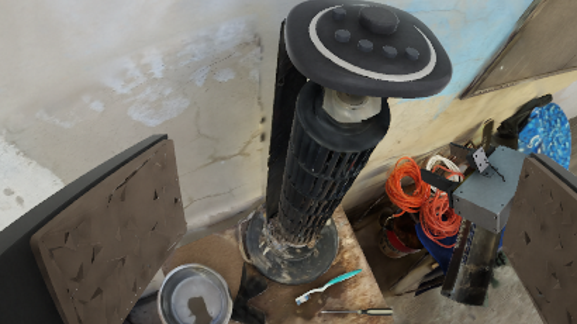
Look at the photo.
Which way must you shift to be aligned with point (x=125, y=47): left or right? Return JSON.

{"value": "left"}

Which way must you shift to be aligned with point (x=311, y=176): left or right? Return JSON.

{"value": "left"}

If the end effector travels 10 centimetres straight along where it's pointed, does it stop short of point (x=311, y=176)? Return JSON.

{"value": true}

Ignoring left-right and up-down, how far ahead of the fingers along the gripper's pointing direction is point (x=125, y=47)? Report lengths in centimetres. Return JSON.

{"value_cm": 28.1}

